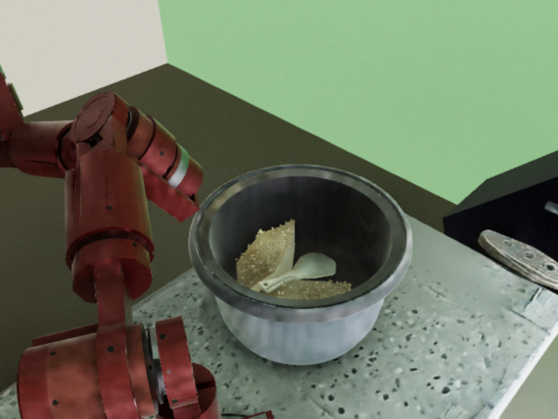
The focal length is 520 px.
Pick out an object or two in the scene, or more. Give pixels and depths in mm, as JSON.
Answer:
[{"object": "grey rounded slab", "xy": [493, 245], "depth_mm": 1363}, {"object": "white rice paddle", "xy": [320, 268], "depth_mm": 833}]

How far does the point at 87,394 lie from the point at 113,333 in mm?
38

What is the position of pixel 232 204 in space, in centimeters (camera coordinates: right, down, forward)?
(-7.2, -0.7, 79.8)

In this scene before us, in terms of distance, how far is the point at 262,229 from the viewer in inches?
34.41

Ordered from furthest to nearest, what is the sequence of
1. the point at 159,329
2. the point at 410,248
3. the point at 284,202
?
1. the point at 284,202
2. the point at 410,248
3. the point at 159,329

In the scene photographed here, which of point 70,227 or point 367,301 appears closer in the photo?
point 70,227

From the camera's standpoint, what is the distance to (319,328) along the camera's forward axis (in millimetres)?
665

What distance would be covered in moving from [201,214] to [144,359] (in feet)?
1.470

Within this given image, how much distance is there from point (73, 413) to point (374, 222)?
562 mm

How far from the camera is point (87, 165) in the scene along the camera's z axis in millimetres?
429

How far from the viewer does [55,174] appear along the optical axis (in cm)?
63.8

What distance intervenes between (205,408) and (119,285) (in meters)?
0.105

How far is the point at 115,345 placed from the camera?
12.39 inches

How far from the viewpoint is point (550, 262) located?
131.5 centimetres

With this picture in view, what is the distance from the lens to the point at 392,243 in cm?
70.4

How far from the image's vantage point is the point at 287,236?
33.27 inches

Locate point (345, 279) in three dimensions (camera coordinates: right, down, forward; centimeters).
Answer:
(10.8, 11.3, 83.2)
